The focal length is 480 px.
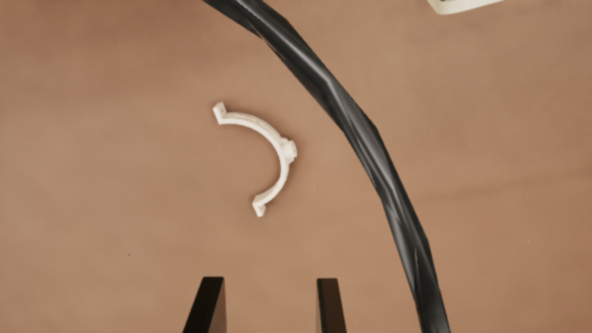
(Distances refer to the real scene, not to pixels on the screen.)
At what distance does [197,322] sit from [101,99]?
516 millimetres

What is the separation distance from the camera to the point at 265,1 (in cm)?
50.8

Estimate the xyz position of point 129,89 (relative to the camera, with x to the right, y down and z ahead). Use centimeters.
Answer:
(-19.9, -9.2, 57.4)

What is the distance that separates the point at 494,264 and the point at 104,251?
1.748ft

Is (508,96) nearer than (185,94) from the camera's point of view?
Yes

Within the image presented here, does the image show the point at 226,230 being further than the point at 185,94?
Yes

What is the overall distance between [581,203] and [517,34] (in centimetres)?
21.7

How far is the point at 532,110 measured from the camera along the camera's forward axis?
0.516 m

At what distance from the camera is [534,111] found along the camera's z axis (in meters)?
0.516

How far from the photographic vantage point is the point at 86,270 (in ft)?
2.335

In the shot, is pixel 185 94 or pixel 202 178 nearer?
pixel 185 94

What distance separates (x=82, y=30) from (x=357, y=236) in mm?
411

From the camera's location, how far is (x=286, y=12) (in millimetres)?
510

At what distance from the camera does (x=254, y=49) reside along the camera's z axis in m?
0.531

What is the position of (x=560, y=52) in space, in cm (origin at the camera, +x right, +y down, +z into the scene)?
(26.8, -11.6, 48.7)

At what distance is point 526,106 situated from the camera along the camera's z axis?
51.5cm

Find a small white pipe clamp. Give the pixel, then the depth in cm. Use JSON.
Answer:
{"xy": [245, 119], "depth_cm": 54.9}

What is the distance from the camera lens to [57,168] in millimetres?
639
